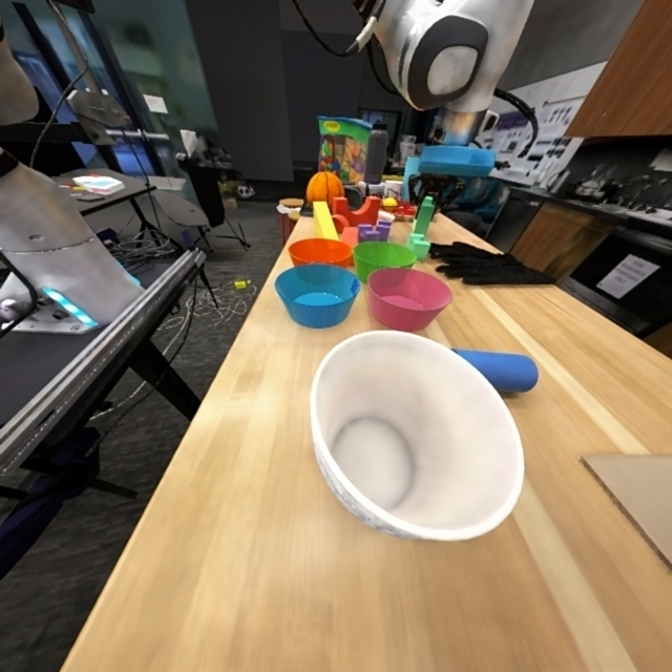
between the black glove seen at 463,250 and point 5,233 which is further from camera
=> The black glove seen at 463,250.
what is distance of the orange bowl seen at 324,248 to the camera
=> 41.1 cm.
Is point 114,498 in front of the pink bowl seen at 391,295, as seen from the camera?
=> No.
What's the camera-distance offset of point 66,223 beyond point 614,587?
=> 19.5 cm.
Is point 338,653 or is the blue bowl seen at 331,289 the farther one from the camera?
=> The blue bowl seen at 331,289.
